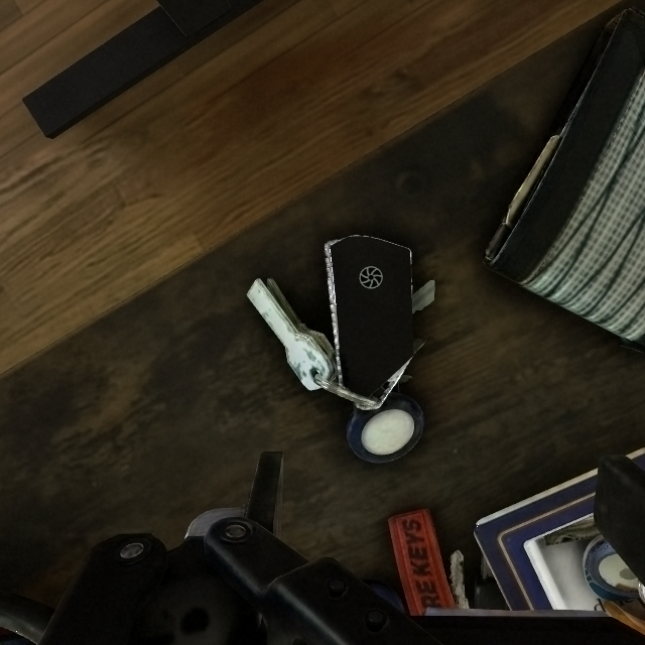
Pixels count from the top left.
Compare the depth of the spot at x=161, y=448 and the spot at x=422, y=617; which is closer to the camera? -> the spot at x=422, y=617
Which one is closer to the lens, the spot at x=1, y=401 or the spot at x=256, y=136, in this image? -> the spot at x=1, y=401
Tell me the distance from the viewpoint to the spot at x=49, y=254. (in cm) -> 103.0 centimetres
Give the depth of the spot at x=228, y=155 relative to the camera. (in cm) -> 98.8 centimetres
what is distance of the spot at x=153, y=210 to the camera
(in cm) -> 100.9 centimetres
